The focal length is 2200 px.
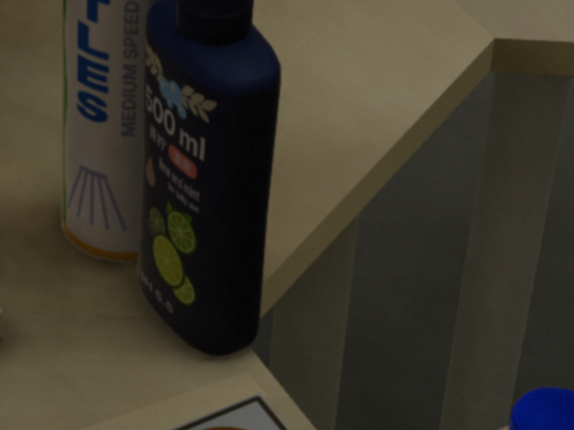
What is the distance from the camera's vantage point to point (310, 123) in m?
1.255

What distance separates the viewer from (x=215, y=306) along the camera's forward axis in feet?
3.534

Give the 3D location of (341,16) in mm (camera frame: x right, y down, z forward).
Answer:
(33, -121, 1341)

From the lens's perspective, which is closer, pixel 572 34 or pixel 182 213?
pixel 182 213

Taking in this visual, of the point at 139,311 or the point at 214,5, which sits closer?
the point at 214,5

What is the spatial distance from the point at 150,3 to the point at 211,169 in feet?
0.289

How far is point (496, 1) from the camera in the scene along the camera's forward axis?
1364 mm

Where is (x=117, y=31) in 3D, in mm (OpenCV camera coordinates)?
(-82, -88, 1058)

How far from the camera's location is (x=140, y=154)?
110.7cm

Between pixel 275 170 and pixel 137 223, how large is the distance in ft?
0.375

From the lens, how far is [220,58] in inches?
39.32

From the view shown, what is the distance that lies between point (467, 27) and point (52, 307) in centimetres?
35.5

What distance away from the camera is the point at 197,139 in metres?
1.021

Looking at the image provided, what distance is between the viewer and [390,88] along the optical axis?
50.66 inches

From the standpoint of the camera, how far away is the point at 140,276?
3.685 feet

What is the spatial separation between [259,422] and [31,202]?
20.2 centimetres
